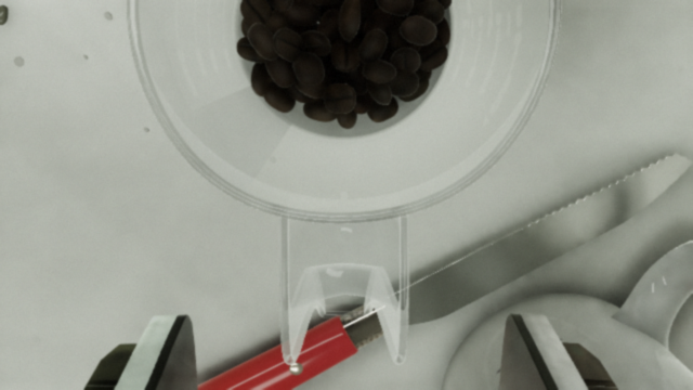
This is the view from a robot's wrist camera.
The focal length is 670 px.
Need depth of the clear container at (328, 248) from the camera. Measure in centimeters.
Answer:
around 14.7 centimeters
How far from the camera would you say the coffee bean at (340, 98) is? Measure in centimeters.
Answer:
around 19.9 centimeters
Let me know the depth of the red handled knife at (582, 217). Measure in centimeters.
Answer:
around 22.2 centimeters
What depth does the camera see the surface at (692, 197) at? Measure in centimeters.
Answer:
around 22.4 centimeters
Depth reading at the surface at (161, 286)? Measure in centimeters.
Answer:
around 23.0 centimeters
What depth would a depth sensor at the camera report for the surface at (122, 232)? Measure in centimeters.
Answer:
around 22.6 centimeters
